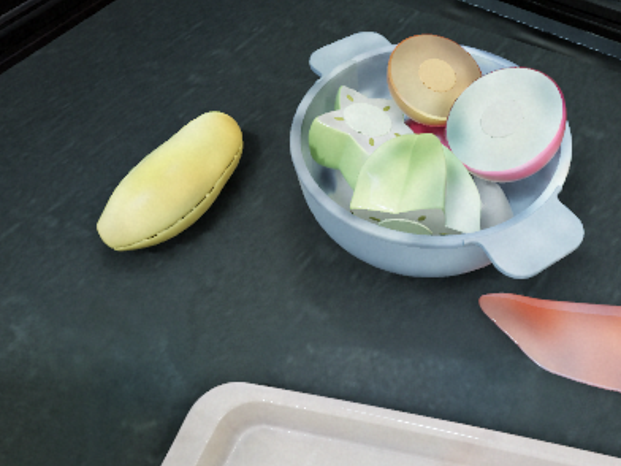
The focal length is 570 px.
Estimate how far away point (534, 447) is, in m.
0.21
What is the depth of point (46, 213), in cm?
29.3
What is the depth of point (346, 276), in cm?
26.9
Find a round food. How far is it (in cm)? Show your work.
Position in the image: (517, 113)
Edges: (465, 166), (552, 79)
Apparent span = √((552 - 465)² + (166 - 79)²) = 123 px
Real span ≈ 4.9 cm
Distance = focal length × real span / apparent span = 570 × 4.9 / 123 = 22.7 cm
